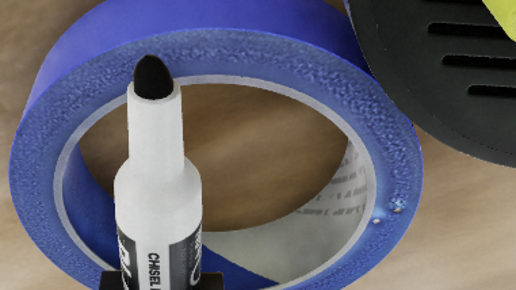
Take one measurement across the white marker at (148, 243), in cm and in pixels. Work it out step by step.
True size ≈ 1.6 cm
Endpoints: (119, 243), (201, 243)
Apparent size = 201 - 119 = 82 px
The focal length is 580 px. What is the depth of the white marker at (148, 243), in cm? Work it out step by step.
Depth = focal length × true size / apparent size = 580 × 1.6 / 82 = 11.3 cm
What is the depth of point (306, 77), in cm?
12.2
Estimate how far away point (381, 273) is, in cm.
20.7
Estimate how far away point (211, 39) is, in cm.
11.7
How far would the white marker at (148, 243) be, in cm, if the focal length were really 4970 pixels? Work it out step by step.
Depth = focal length × true size / apparent size = 4970 × 1.6 / 82 = 97.0 cm
